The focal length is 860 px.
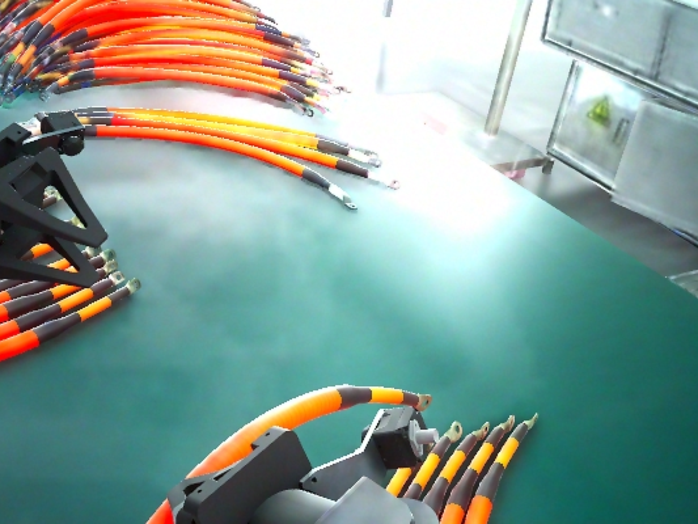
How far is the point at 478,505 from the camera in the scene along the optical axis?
0.80 metres

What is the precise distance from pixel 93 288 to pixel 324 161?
21.02 inches

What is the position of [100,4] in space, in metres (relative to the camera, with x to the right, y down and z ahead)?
(-0.468, -0.484, 1.625)

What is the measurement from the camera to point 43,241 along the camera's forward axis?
674 mm

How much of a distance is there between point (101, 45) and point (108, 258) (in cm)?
64.7

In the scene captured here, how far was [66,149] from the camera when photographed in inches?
27.08

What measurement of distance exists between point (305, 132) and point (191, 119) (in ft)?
0.64

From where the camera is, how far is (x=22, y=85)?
1460 mm

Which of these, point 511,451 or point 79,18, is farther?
point 79,18

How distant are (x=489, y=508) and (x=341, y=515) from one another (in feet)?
1.51

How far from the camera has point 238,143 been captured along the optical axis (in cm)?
141.4

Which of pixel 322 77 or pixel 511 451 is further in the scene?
pixel 322 77

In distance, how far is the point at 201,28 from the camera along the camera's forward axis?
1.71m

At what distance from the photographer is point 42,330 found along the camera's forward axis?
3.000 feet

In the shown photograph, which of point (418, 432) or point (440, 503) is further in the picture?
point (440, 503)

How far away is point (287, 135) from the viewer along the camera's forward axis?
4.850 feet

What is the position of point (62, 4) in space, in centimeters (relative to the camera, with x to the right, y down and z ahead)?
(-51.3, -46.1, 154.4)
